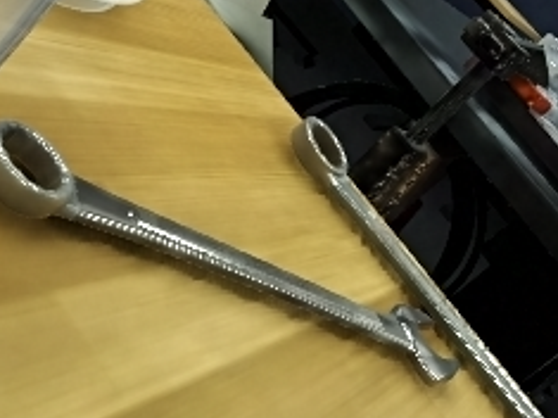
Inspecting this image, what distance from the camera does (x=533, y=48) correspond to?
461mm

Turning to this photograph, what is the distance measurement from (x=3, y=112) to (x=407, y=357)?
0.134 metres

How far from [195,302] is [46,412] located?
0.057 meters

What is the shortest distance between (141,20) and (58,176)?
127mm

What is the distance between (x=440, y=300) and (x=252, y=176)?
3.24 inches

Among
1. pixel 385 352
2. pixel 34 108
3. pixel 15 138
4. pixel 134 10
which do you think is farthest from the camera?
pixel 134 10

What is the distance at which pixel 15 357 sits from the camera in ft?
0.475

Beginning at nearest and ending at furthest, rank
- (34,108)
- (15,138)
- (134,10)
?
1. (15,138)
2. (34,108)
3. (134,10)

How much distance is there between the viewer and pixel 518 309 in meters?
0.545

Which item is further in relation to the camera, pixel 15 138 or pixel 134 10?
pixel 134 10

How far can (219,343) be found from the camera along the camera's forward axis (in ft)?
0.621

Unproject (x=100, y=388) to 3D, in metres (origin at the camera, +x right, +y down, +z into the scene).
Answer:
(-0.032, 0.032, 0.154)

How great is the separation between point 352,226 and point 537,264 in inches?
10.80

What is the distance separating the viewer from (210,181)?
0.242 metres

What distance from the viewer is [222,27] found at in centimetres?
35.0

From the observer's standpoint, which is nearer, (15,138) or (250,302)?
(15,138)

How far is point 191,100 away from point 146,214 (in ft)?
0.288

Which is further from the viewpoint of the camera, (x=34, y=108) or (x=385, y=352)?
(x=385, y=352)

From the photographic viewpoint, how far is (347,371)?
0.728 ft

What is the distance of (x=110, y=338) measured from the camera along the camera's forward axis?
0.165 m

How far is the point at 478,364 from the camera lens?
27.9cm

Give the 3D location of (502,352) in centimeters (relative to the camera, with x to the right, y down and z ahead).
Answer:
(15.0, 9.7, 55.0)

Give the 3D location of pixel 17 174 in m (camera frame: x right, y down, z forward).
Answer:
(-0.049, -0.007, 0.163)
